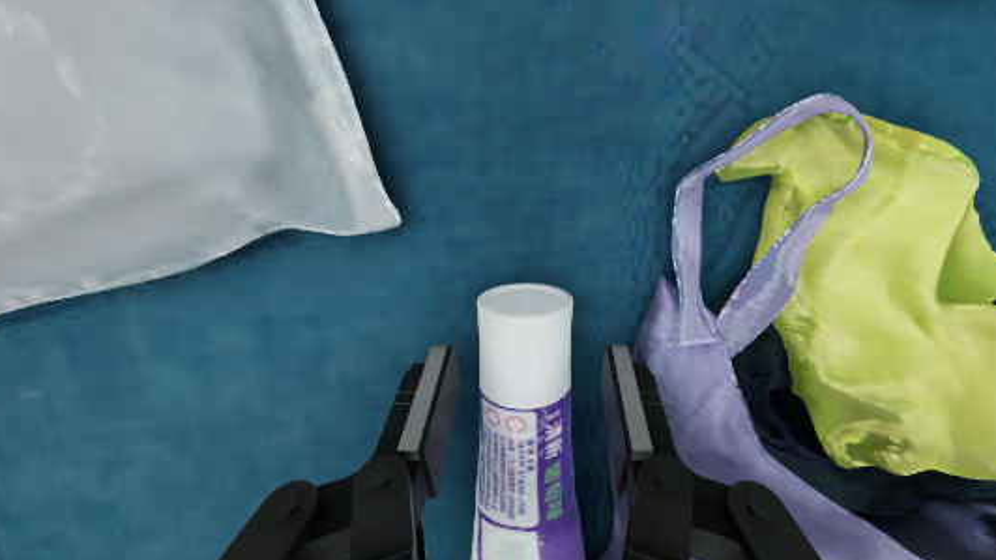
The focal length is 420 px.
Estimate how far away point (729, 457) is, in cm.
13.6
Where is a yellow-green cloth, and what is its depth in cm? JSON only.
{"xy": [903, 319], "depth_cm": 13.4}
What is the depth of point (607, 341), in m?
0.163
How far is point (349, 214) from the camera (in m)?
0.141
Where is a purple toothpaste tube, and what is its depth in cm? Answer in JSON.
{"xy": [536, 456], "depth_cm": 13.6}
